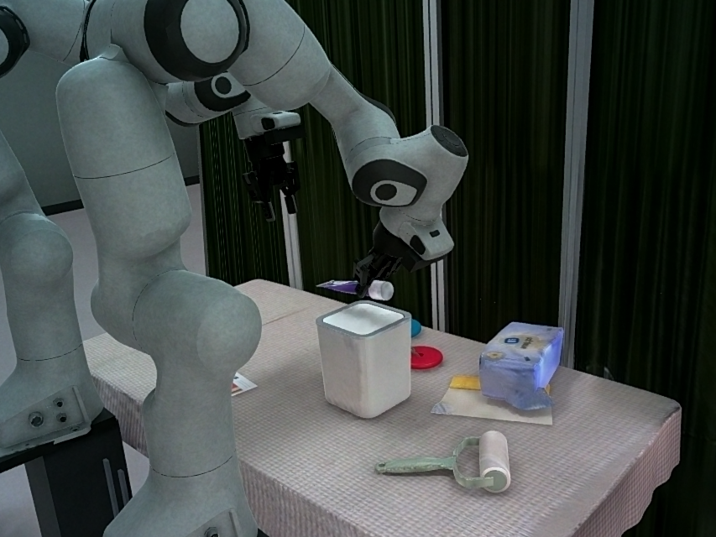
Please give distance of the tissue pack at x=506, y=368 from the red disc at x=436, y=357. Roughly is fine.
Just about 22 cm.
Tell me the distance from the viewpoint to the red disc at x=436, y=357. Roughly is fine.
144 cm.
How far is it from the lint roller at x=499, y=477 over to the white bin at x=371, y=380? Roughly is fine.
About 29 cm, straight-line.
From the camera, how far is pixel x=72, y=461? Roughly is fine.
It's roughly 125 cm from the lens.
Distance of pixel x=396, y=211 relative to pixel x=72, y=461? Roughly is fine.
My estimate is 74 cm.
